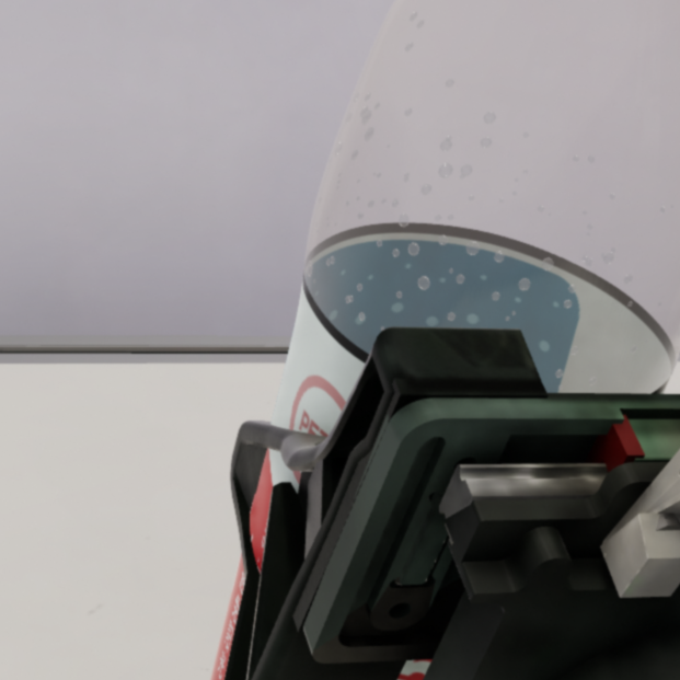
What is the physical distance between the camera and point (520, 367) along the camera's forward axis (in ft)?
1.039

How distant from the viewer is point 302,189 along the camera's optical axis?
971 millimetres

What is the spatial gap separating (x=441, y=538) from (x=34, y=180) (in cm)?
66.7

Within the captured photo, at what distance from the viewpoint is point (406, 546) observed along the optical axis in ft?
1.058

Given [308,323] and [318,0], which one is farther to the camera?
[318,0]

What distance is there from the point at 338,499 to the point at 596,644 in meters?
0.041

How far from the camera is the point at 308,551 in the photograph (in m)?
0.338

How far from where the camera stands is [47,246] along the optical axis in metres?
0.980

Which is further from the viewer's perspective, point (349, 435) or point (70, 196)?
point (70, 196)

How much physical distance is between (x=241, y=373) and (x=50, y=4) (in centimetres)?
17.2

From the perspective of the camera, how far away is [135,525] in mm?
787

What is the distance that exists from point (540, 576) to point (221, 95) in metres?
0.666

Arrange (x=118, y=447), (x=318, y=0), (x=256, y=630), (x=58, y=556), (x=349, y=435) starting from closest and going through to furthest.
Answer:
(x=349, y=435), (x=256, y=630), (x=58, y=556), (x=118, y=447), (x=318, y=0)

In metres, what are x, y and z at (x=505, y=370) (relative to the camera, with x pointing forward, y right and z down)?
(0.315, 0.022, 0.004)

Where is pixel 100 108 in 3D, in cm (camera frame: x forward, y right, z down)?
(95.6, -9.8, -9.4)

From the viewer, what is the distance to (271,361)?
3.058 ft

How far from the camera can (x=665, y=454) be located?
0.315m

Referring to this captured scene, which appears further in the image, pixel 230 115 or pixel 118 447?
pixel 230 115

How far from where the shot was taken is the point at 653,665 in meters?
0.319

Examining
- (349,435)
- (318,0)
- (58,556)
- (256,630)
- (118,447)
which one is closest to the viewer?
(349,435)

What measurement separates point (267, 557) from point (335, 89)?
585 millimetres

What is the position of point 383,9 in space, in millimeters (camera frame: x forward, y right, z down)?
(940, 18, -133)

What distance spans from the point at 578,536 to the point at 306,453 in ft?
0.191
